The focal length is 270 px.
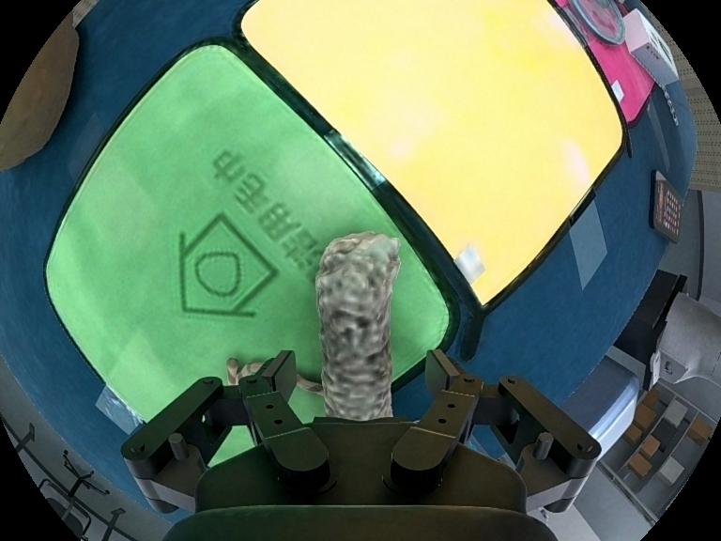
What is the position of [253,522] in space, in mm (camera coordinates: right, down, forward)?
(-12, 28, 18)

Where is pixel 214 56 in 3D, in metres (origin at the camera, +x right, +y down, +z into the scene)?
(-0.095, -0.140, 0.117)

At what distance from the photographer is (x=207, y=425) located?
8.8cm

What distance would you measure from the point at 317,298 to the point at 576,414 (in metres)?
0.495

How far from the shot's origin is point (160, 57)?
0.110 meters

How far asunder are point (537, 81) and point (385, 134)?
148 mm

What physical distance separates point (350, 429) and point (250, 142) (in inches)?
6.03

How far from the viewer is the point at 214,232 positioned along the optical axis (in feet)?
0.480

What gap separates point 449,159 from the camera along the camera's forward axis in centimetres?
15.4

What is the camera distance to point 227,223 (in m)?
0.146

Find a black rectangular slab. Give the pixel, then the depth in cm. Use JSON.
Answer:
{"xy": [656, 217], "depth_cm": 19.2}

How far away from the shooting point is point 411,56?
134 millimetres

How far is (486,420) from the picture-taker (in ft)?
0.298

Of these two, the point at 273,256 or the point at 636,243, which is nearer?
the point at 273,256

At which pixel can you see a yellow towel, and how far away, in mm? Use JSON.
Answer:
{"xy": [473, 96], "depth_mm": 145}

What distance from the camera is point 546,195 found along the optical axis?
16.9 centimetres

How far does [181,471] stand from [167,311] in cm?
13.7

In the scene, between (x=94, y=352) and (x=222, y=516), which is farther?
(x=94, y=352)

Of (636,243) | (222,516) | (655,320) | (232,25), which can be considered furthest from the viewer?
(655,320)
